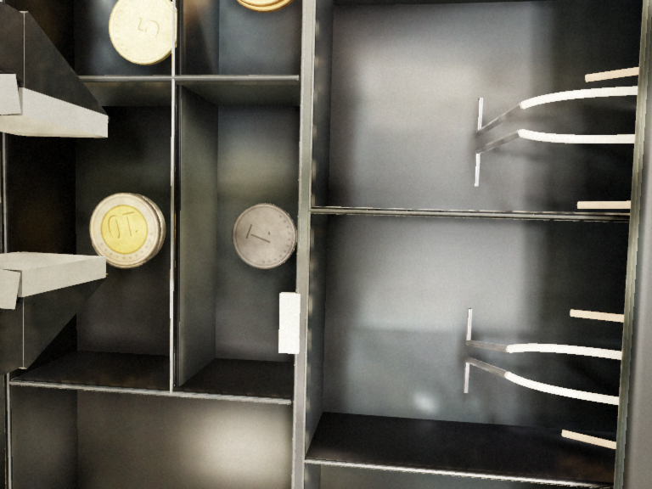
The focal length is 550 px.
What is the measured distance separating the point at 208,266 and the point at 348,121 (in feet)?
0.235

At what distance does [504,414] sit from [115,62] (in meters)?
0.191

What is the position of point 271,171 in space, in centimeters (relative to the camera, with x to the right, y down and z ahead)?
(-2.0, -2.6, 20.0)

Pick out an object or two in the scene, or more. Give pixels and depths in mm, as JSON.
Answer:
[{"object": "grey coin", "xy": [269, 227], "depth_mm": 199}]

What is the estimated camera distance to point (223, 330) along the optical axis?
0.207 m

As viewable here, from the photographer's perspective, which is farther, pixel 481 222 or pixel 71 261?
pixel 481 222

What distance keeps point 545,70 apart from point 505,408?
0.118 metres

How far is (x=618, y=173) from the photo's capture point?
0.186 metres

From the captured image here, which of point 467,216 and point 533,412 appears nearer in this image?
point 467,216

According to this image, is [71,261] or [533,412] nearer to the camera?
[71,261]

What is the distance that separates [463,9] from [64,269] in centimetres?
15.0

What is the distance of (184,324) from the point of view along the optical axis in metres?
0.177

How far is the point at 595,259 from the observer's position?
189 millimetres

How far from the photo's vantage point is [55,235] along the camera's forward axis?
198mm

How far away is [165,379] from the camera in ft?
0.594

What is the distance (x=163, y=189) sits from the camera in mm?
206

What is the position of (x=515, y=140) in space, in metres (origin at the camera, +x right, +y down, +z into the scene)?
(0.065, -0.036, 0.189)

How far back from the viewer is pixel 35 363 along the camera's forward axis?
0.190 meters
